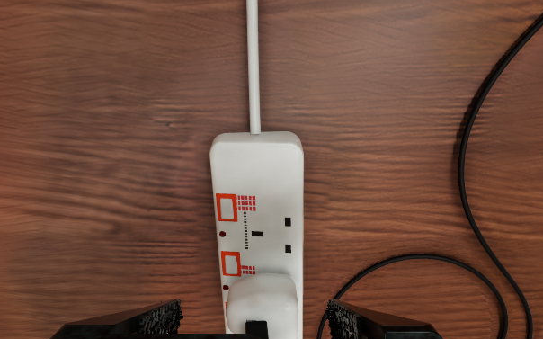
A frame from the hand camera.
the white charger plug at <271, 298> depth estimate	23cm
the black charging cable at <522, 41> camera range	24cm
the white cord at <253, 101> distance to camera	24cm
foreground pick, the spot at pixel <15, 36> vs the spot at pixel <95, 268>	the spot at pixel <15, 36>
